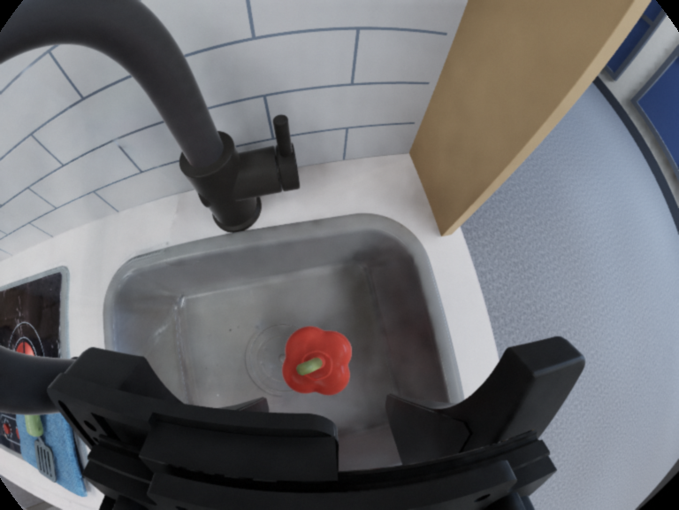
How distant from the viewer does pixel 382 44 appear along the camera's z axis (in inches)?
4.51

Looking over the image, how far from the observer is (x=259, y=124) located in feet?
0.502

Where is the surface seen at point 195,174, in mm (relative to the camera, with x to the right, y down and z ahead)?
(-72, -40, 124)

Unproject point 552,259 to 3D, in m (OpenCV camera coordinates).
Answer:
(0.855, 0.020, 0.900)

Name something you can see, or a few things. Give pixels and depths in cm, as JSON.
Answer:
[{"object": "tap lever", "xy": [285, 174], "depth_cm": 14.8}, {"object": "red pepper", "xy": [321, 362], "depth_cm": 16.2}]

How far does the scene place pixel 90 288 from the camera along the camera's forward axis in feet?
0.537

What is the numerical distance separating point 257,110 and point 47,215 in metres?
0.214

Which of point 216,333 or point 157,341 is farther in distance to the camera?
point 216,333

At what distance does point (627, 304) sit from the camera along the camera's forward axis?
85.6 centimetres

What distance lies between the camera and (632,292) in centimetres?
87.7

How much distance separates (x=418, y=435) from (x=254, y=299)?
0.179 metres

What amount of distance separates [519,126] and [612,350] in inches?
56.39

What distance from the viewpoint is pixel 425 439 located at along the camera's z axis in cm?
8.7

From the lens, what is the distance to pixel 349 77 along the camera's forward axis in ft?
0.438

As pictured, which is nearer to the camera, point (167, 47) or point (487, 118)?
point (167, 47)

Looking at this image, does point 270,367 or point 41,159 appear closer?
point 41,159

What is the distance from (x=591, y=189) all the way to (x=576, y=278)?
611 mm

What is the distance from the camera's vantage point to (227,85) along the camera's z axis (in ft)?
0.391
